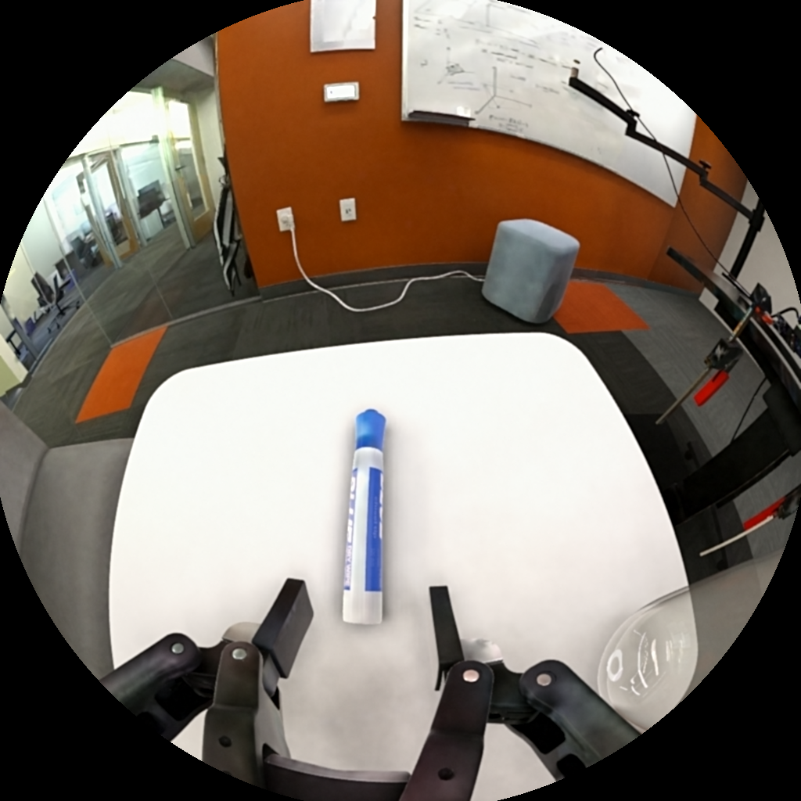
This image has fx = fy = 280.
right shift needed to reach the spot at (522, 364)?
Yes

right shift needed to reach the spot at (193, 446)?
No

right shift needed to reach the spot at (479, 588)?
Yes

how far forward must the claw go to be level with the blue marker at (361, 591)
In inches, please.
0.4 in in the pointing direction.

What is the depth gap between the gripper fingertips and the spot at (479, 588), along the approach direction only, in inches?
1.0 in forward.

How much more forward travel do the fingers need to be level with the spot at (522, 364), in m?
Roughly 0.137 m ahead of the tips.

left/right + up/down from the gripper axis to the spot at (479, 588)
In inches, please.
Shift 2.1 in right and 0.8 in down.

